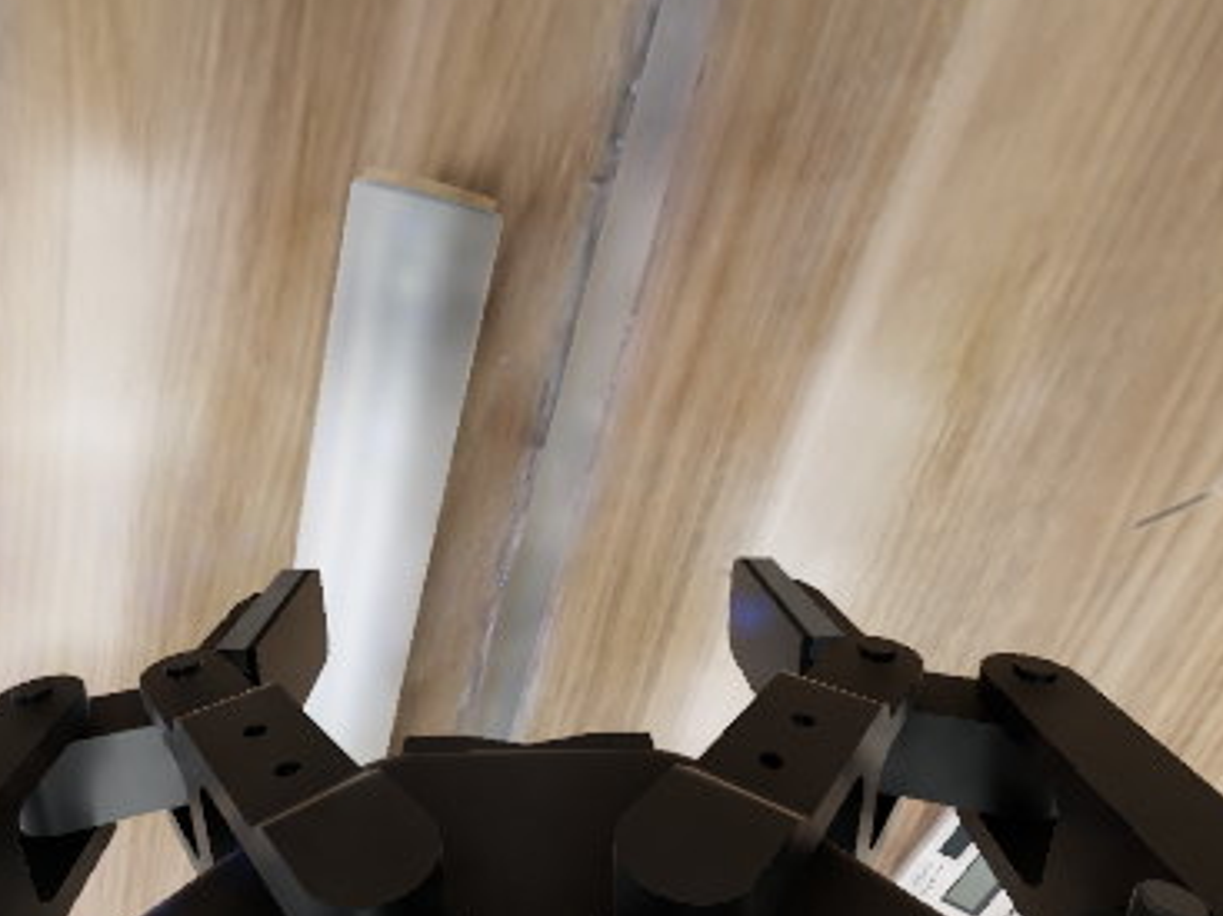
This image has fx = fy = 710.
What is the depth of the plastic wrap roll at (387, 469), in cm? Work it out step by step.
True span ≈ 4.5 cm
Edge pixels: (310, 454), (445, 481)
Span in pixels = √((445 − 310)² + (481 − 454)²) = 138 px
Distance = focal length × true span / span in pixels = 710 × 4.5 / 138 = 23.2 cm
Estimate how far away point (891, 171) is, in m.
0.212
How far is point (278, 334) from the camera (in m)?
0.265
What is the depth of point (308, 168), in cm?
24.5
